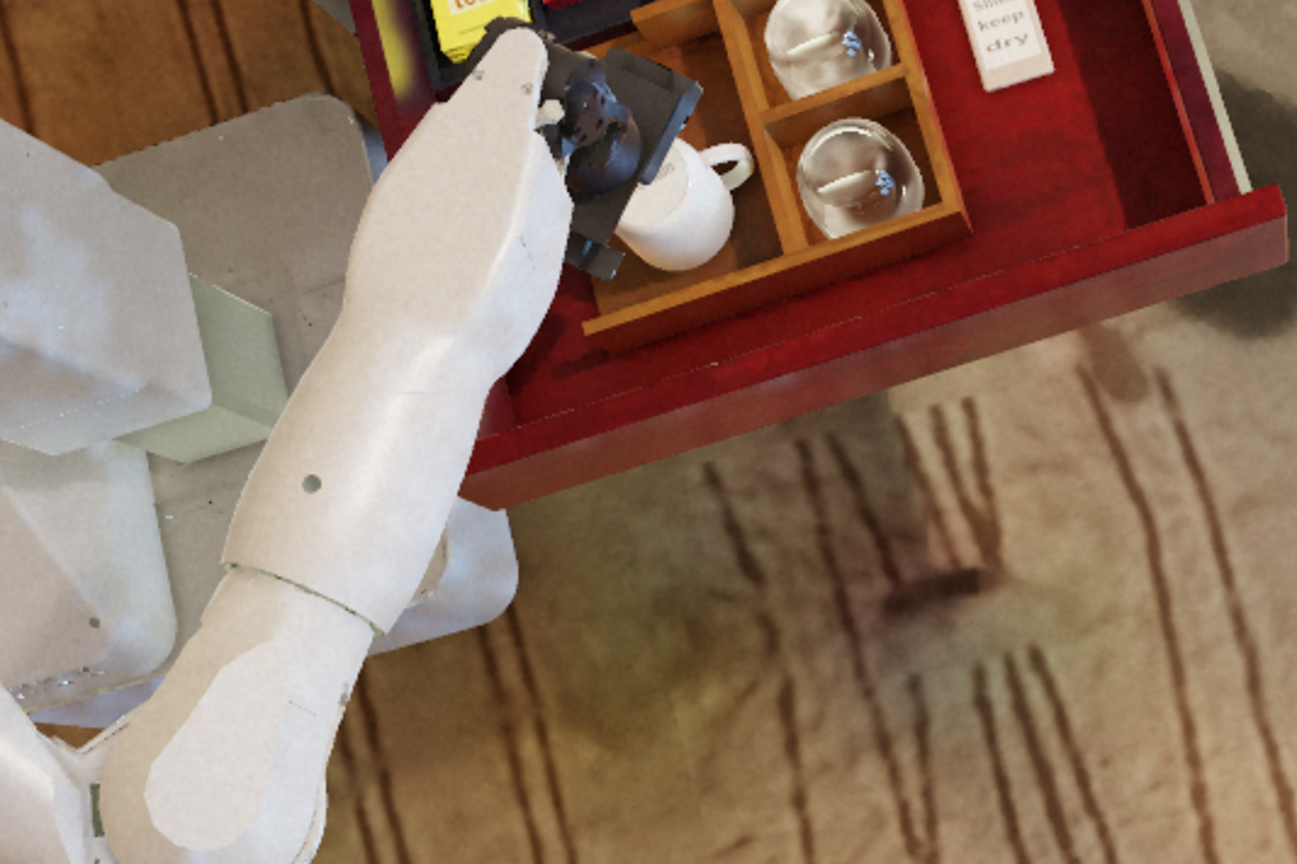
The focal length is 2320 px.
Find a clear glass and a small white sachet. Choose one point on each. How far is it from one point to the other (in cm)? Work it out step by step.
Clear glass: at (831, 23), depth ≈ 149.7 cm
Small white sachet: at (1018, 54), depth ≈ 154.3 cm
Difference in the image plane ≈ 12.9 cm
Depth difference = 154.3 - 149.7 = 4.6 cm
Total distance = sqrt(difference in the image plane^2 + depth difference^2) = sqrt(12.9^2 + 4.6^2) = 13.7 cm
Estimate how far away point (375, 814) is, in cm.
231.8
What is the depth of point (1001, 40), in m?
1.548
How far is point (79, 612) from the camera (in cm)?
201.8
